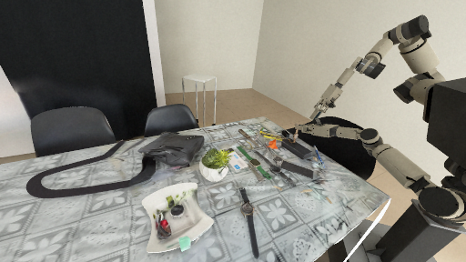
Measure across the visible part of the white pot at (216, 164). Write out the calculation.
Actual size ≈ 12.9 cm
Edges: (209, 180), (218, 150)
Size in pixels = sqrt((218 - 209)^2 + (180 - 150)^2) = 31 px
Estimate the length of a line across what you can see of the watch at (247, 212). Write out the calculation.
Actual size ≈ 22.5 cm
Edges: (244, 187), (252, 252)
Size in pixels = sqrt((252 - 244)^2 + (252 - 187)^2) = 65 px
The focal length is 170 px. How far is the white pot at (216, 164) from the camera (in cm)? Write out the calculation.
Depth = focal length * actual size / size in pixels = 170 * 12.9 / 31 = 70.7 cm
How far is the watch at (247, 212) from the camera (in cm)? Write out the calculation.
Depth = focal length * actual size / size in pixels = 170 * 22.5 / 65 = 58.8 cm
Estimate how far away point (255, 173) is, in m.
0.779
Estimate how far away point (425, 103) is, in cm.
75.0
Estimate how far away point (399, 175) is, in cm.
53.0
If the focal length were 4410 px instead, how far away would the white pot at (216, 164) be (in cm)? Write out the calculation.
Depth = focal length * actual size / size in pixels = 4410 * 12.9 / 31 = 1835.1 cm
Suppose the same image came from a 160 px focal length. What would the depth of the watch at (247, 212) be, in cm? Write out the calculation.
Depth = focal length * actual size / size in pixels = 160 * 22.5 / 65 = 55.4 cm
